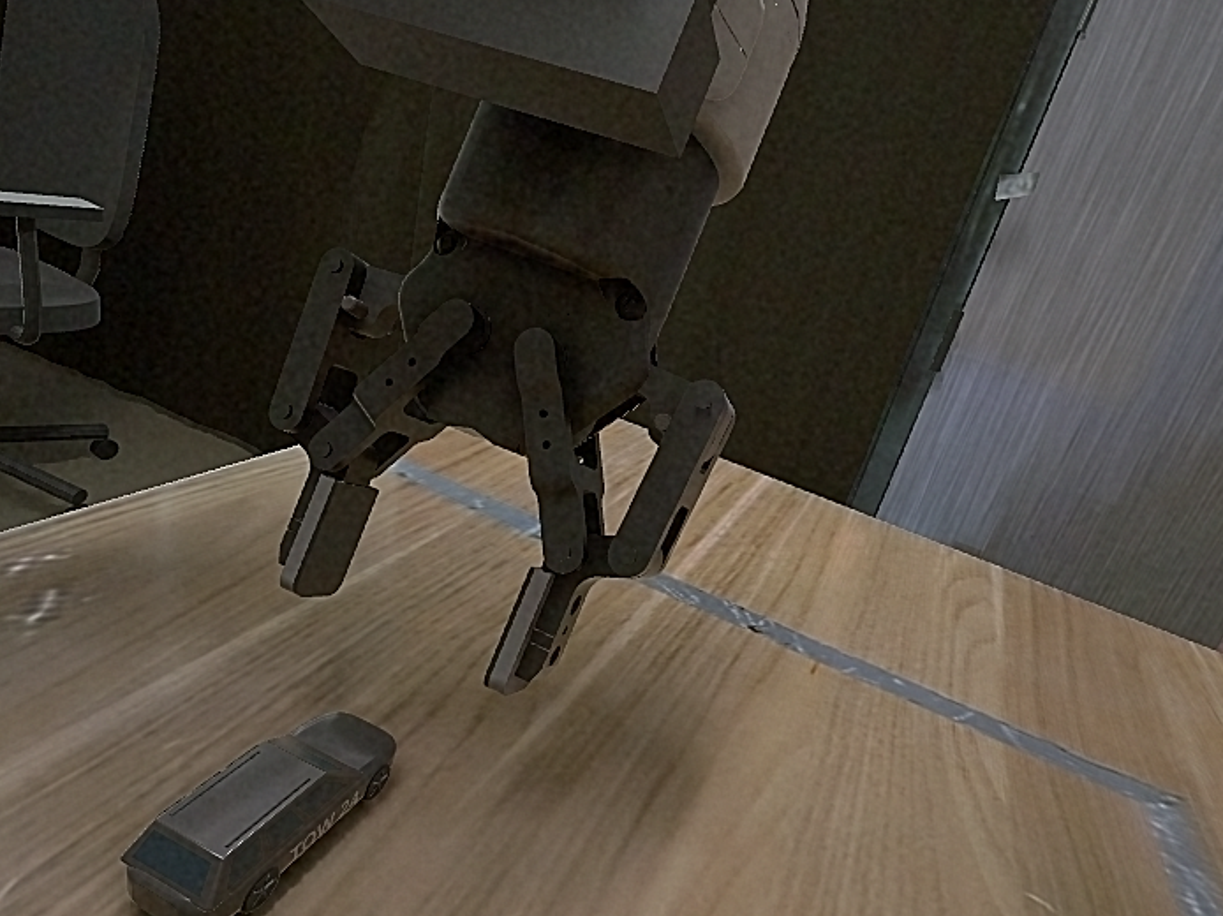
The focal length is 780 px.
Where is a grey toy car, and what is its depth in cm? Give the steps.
Position in the image: (259, 793)
Edge pixels: (218, 772), (297, 855)
Apparent size = √((297 - 218)² + (855 - 772)²) = 115 px
Physical size ≈ 2.9 cm
Depth = focal length × physical size / apparent size = 780 × 2.9 / 115 = 19.7 cm
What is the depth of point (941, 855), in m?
0.279
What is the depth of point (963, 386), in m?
1.639
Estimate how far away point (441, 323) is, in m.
0.226
